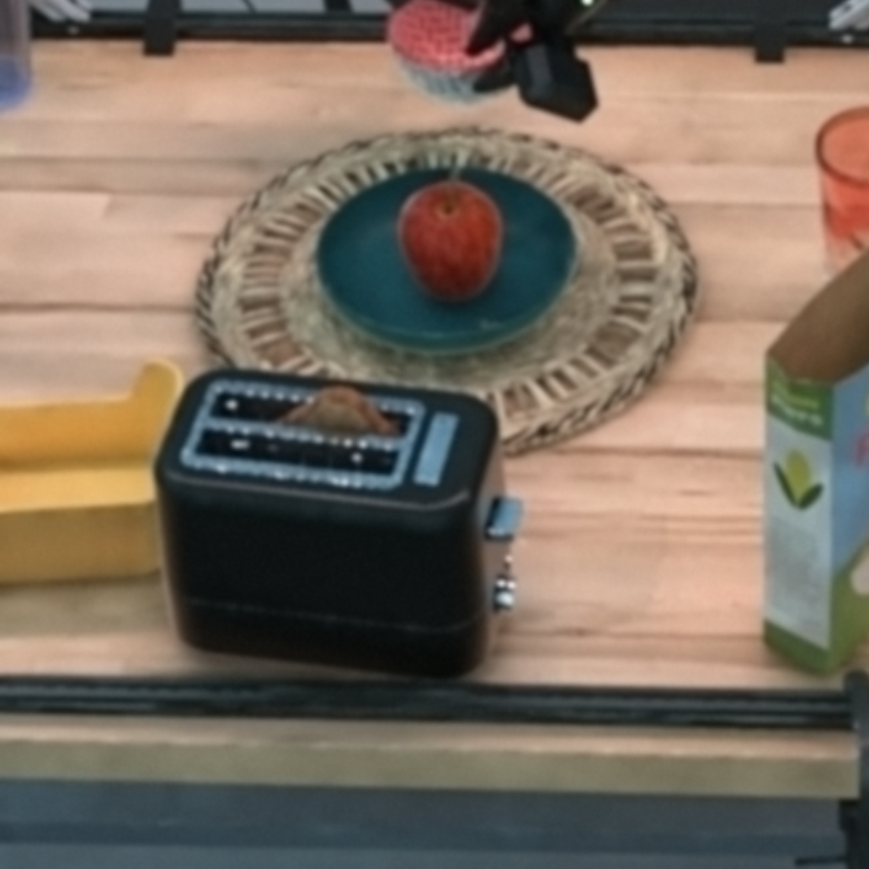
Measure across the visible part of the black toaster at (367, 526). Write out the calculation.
Actual span ≈ 23.3 cm
Edges: (155, 503), (512, 542)
Span in the image = √((512 - 155)² + (542 - 503)²) = 359 px
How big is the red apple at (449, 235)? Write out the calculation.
Actual span ≈ 8.7 cm
Edges: (420, 190), (483, 287)
Span in the image = √((483 - 420)² + (287 - 190)²) = 116 px
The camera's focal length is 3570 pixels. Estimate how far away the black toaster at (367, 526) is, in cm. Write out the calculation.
Distance = focal length · actual span / span in the image = 3570 · 23.3 / 359 = 231.7 cm
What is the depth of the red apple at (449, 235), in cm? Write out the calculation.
Distance = focal length · actual span / span in the image = 3570 · 8.7 / 116 = 267.7 cm
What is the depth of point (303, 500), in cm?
229.8
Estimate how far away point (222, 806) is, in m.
2.965
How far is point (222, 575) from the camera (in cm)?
234.9
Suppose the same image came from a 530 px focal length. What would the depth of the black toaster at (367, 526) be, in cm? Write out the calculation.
Distance = focal length · actual span / span in the image = 530 · 23.3 / 359 = 34.4 cm
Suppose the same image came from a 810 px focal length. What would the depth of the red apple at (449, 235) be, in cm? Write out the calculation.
Distance = focal length · actual span / span in the image = 810 · 8.7 / 116 = 60.7 cm
